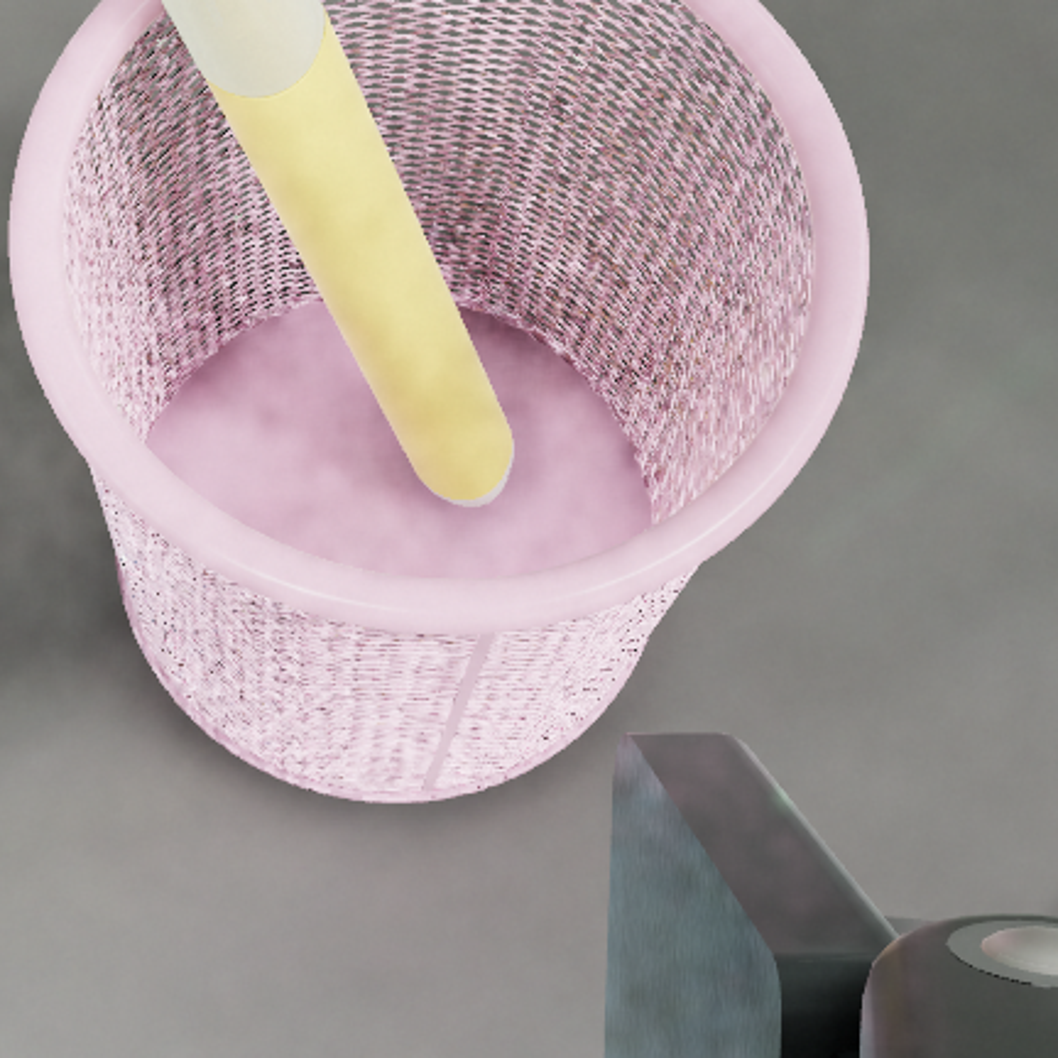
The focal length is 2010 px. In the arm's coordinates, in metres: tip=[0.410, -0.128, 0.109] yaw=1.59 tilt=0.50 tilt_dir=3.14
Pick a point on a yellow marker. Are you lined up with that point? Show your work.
Yellow marker: pixel (339, 189)
Where the gripper would land: below the image
Offset right in the image ≈ 0.011 m
Offset up in the image ≈ 0.096 m
Image right, in the arm's axes = (cos(yaw), sin(yaw)) = (cos(1.59), sin(1.59)) = (-0.019, 1.000)
Image up, in the arm's axes = (-sin(yaw), cos(yaw)) = (-1.000, -0.019)
Move = offset right * image right + offset up * image up = 0.011 * (-0.019, 1.000) + 0.096 * (-1.000, -0.019) = (-0.096, 0.009) m
New position = tip + move = (0.410, -0.128) + (-0.096, 0.009) = (0.314, -0.119) m
Length of the move = sqrt((-0.096)^2 + 0.009^2) = 0.096 m
Lined up (within 0.02 m)? 0.096 >= 0.02, so no
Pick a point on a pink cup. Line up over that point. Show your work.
Pink cup: pixel (285, 493)
Where the gripper would land: below the image
Offset right in the image ≈ 0.006 m
Offset up in the image ≈ 0.088 m
Image right, in the arm's axes = (cos(yaw), sin(yaw)) = (cos(1.59), sin(1.59)) = (-0.019, 1.000)
Image up, in the arm's axes = (-sin(yaw), cos(yaw)) = (-1.000, -0.019)
Move = offset right * image right + offset up * image up = 0.006 * (-0.019, 1.000) + 0.088 * (-1.000, -0.019) = (-0.088, 0.004) m
New position = tip + move = (0.410, -0.128) + (-0.088, 0.004) = (0.322, -0.124) m
Length of the move = sqrt((-0.088)^2 + 0.004^2) = 0.088 m
Already lined up (within 0.02 m)? 0.088 >= 0.02, so no
